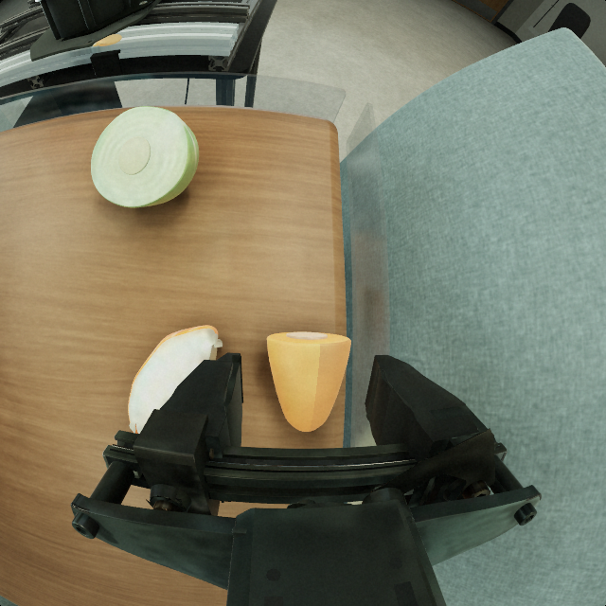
farther target (point 472,255, the halved green vegetable at 128,164): point 472,255
camera-to-point 237,285 distance: 14.4 cm
point 221,602 z distance from camera: 10.3 cm
